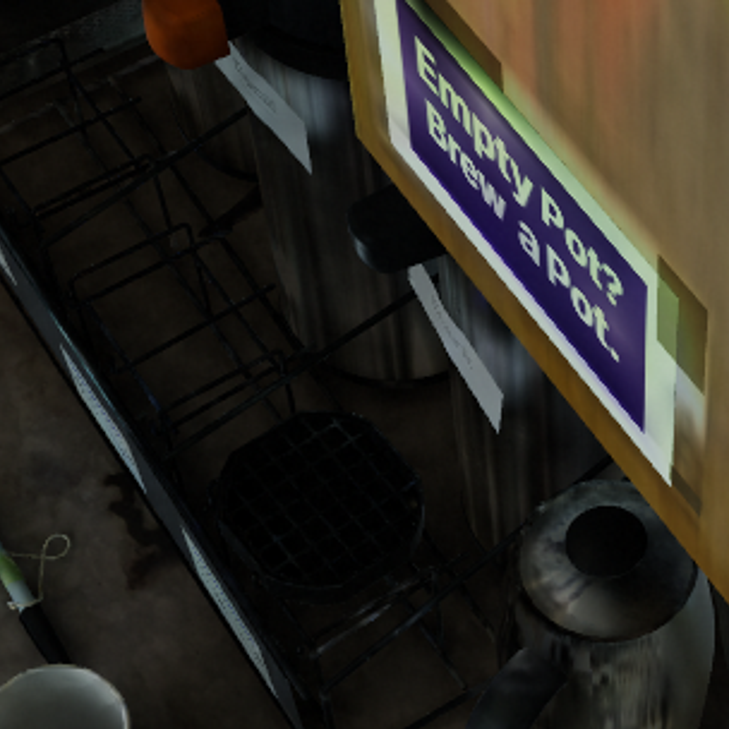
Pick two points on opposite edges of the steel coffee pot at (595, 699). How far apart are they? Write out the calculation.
Real size ~ 11.4 cm
Edges: (494, 632), (707, 687)
Size in the image = sqrt((707 - 494)**2 + (687 - 632)**2) = 220 px
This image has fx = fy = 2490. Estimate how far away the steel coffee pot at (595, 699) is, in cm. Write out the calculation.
Distance from the camera = focal length * real size / size in the image = 2490 * 11.4 / 220 = 129.0 cm
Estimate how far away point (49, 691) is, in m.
1.34
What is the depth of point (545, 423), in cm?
128.2
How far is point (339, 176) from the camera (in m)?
1.33
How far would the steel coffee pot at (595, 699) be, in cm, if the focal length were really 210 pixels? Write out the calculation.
Distance from the camera = focal length * real size / size in the image = 210 * 11.4 / 220 = 10.9 cm
